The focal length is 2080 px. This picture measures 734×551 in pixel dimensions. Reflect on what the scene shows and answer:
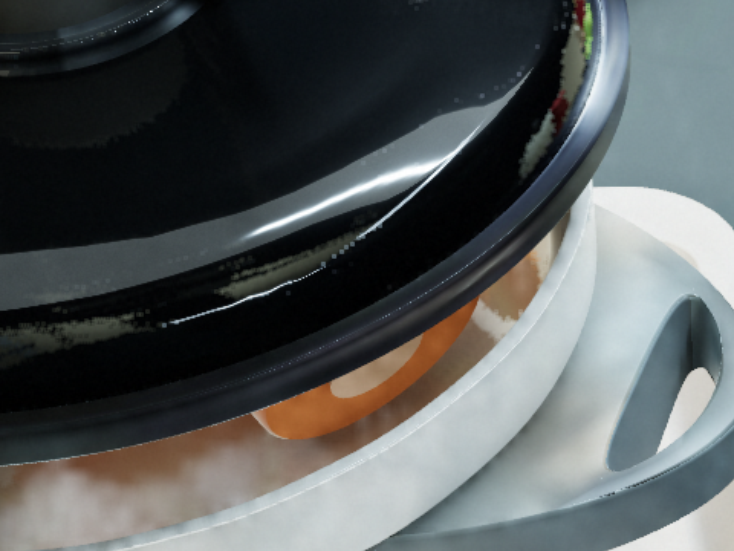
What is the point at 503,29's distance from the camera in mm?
209

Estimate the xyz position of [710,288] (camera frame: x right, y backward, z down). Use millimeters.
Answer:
(38, -234, 1)

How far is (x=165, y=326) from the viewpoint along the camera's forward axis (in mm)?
182

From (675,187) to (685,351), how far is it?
10.1 centimetres

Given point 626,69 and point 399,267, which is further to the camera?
point 626,69

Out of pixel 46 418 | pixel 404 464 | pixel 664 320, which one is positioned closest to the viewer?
pixel 46 418

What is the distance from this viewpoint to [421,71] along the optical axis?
0.668 feet

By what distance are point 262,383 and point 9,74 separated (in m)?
0.05

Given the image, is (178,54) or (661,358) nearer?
(178,54)

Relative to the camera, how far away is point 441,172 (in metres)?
0.19

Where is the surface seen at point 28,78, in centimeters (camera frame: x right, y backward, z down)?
(-3.4, -20.8, -2.0)

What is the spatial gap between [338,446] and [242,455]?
13 mm

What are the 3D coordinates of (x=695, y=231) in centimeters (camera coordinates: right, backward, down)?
(4.8, -30.6, -0.6)

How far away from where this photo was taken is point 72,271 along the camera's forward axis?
0.18 m

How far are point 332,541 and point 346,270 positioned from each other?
3.2 cm

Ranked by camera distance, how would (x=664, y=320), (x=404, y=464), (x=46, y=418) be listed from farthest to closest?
(x=664, y=320) → (x=404, y=464) → (x=46, y=418)

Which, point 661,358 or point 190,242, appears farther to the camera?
point 661,358

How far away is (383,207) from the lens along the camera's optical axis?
19.0 cm

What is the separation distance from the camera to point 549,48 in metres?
0.21

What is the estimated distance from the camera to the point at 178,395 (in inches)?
7.09

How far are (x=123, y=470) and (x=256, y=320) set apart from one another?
0.11 metres

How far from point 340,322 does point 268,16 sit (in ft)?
0.14

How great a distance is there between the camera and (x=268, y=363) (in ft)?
0.60
